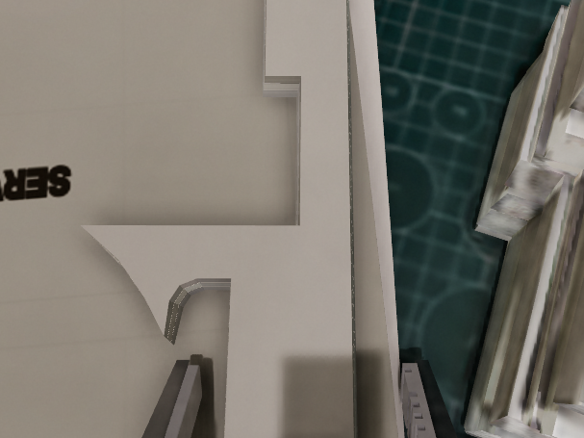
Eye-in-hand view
Distance from the fingertips to point (555,114): 98 millimetres.
Lining my fingers up with point (198,129) takes a sideways move of 36 millimetres left.
Measured at the fingertips, my distance to point (272,214) is 53 millimetres.
To point right at point (198,129), the image-frame shift for the gripper is up.
